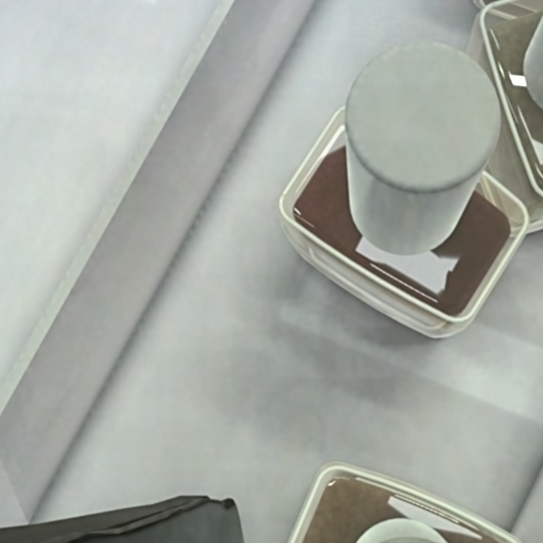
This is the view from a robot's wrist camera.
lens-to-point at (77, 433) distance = 136 mm
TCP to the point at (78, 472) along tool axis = 39 mm
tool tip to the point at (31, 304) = 90 mm
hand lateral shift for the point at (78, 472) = left: 56 mm
